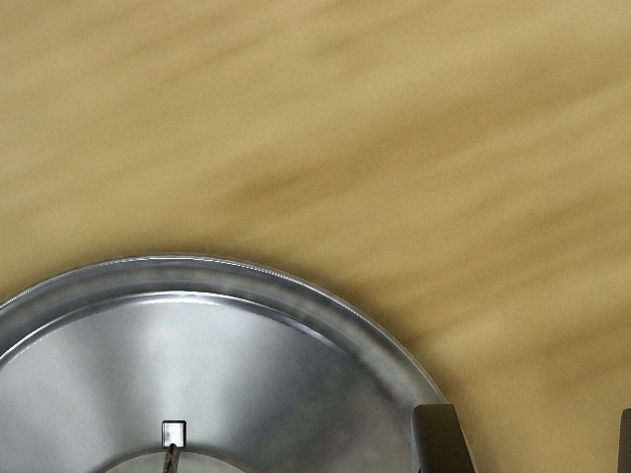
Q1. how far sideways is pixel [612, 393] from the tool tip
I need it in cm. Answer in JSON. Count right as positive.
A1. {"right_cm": 2.2}

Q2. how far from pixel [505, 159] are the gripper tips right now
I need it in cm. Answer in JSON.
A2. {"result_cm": 5.6}

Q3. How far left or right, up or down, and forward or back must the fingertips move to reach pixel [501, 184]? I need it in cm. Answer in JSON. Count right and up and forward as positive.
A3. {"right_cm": -0.1, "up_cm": 3.9, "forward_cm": 3.5}

